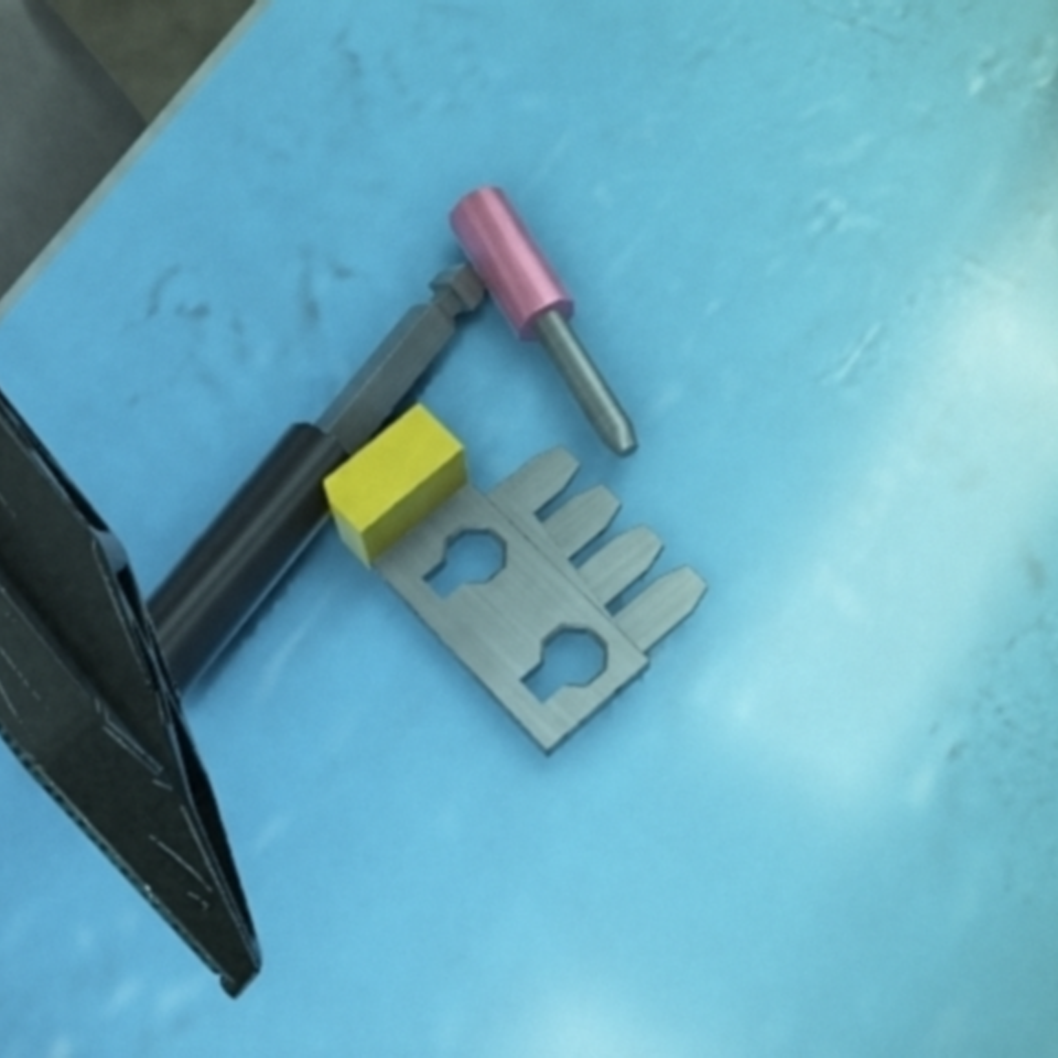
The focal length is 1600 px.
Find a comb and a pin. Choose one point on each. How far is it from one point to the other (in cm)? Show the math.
Comb: pixel (404, 516), depth ≈ 26.5 cm
Pin: pixel (508, 236), depth ≈ 28.2 cm
Difference across the image ≈ 5.3 cm
Depth difference = 28.2 - 26.5 = 1.7 cm
Distance = √(difference across the image² + depth difference²) = √(5.3² + 1.7²) = 5.6 cm
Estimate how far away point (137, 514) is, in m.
0.28
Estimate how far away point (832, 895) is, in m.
0.24
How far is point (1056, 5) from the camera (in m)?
0.30
